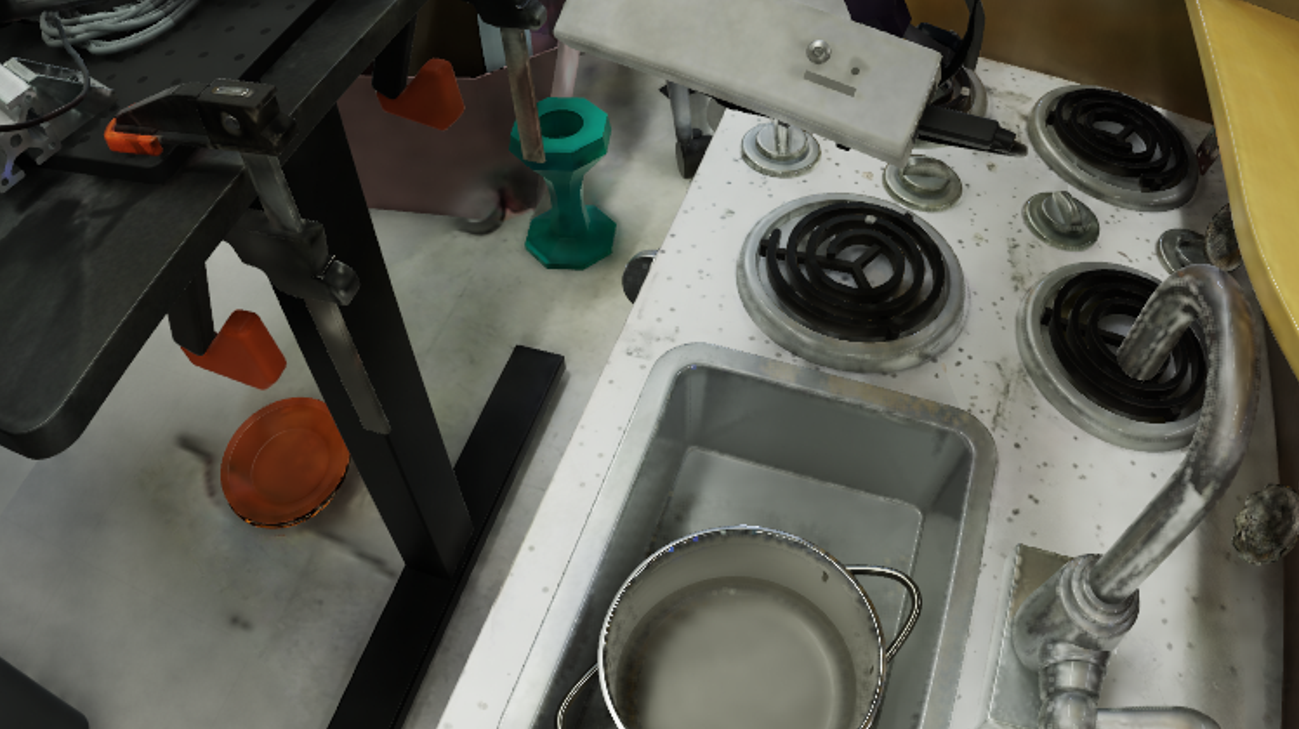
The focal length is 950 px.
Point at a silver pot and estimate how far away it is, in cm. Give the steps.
Pixel: (782, 655)
Edge pixels: (604, 619), (876, 712)
Size in the image = √((876 − 604)² + (712 − 619)²) = 287 px
Actual size ≈ 12.9 cm
Distance from the camera = focal length × actual size / size in the image = 950 × 12.9 / 287 = 42.7 cm
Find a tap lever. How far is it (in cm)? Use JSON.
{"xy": [1074, 728], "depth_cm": 32.5}
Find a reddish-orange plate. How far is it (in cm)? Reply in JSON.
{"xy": [287, 471], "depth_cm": 111.9}
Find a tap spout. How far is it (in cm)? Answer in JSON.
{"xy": [1233, 431], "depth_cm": 25.2}
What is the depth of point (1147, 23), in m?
0.59
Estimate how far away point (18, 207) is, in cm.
40.2
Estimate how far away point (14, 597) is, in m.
1.04
